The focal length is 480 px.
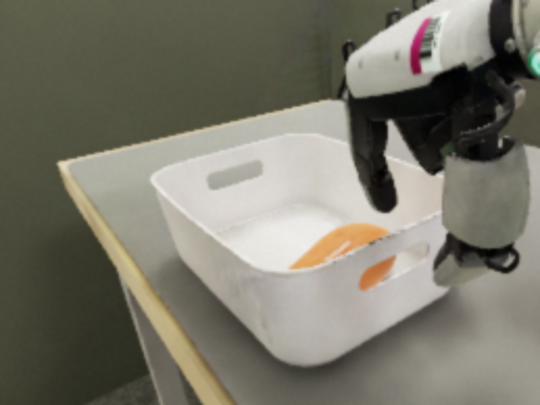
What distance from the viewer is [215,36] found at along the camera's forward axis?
4.363 ft

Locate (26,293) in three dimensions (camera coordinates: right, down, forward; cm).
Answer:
(-58.7, 22.6, 130.8)

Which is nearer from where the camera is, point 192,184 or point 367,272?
point 367,272

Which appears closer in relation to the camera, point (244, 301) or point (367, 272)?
point (244, 301)

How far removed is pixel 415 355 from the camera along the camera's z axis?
1.134ft

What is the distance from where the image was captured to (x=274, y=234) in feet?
1.814

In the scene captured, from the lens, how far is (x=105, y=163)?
0.887 m

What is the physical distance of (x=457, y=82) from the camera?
20.9 cm

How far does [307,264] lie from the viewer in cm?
39.3

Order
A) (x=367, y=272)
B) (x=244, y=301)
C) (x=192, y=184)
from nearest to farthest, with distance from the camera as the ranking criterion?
(x=244, y=301) → (x=367, y=272) → (x=192, y=184)

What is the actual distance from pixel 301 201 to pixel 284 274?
1.019 feet

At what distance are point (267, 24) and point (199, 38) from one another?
20.5 centimetres

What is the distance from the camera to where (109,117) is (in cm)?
127.2

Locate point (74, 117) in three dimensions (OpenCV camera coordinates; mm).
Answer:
(-447, -197, 1237)

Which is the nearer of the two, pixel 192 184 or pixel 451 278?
pixel 451 278

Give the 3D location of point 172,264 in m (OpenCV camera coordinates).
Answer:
(-0.098, 0.065, 0.530)

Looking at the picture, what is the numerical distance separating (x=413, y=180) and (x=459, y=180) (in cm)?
23.6

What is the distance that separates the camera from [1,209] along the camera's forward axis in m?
1.227

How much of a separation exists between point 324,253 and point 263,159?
0.213 m

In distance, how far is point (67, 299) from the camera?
1.360m

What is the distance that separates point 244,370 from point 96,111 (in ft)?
3.376

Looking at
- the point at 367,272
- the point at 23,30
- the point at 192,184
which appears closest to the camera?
the point at 367,272

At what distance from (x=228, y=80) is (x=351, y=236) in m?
1.057
